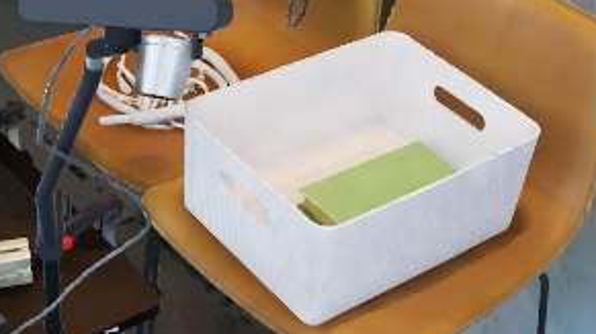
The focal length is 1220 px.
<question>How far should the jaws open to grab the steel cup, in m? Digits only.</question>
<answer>0.07</answer>
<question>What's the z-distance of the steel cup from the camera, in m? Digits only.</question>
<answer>1.45</answer>
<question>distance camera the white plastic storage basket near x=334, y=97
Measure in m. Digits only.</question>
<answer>1.72</answer>
